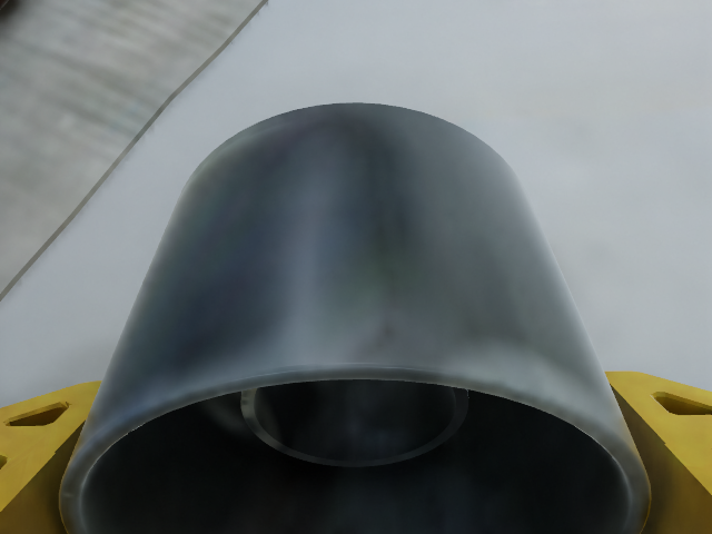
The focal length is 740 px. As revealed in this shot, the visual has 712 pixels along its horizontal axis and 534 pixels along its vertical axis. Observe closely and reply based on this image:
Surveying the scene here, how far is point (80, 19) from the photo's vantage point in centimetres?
18.7

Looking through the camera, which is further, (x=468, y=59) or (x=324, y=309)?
(x=468, y=59)

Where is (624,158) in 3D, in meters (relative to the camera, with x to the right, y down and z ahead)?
(0.061, -0.025, 0.169)

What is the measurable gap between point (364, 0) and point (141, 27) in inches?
2.21

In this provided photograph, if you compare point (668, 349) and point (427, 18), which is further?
point (427, 18)

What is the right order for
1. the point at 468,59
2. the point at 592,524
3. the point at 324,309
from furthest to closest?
the point at 468,59
the point at 592,524
the point at 324,309

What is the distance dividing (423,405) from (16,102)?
0.134m

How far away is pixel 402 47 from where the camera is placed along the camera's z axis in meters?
0.183

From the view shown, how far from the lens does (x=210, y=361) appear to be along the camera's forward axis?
0.060 metres

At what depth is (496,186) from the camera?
0.277 ft

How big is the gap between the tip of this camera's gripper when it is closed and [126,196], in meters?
0.096

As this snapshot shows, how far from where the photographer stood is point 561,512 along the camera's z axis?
9.0 cm

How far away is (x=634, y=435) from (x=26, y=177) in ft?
0.474

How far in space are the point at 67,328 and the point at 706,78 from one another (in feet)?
0.515

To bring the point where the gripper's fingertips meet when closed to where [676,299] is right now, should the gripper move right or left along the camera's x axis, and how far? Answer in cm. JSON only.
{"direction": "right", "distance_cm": 6.8}

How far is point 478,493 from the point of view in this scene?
0.103 meters

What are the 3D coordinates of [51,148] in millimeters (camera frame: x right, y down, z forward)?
(-71, -28, 174)

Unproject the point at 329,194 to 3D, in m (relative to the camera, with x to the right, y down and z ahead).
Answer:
(-0.003, -0.007, 0.074)

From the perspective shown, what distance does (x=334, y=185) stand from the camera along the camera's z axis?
0.246ft

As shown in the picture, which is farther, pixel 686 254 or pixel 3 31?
pixel 3 31

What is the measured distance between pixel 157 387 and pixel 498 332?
2.9 cm

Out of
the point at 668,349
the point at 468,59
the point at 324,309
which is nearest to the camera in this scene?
the point at 324,309

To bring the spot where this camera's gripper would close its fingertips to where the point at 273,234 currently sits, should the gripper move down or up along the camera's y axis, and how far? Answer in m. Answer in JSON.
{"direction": "up", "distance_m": 0.021}

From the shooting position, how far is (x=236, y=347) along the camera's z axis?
2.36 inches

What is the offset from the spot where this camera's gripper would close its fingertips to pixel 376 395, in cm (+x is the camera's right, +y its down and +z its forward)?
(0.3, 0.0, 0.6)

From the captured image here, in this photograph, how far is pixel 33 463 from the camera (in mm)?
73

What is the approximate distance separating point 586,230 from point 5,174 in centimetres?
13.3
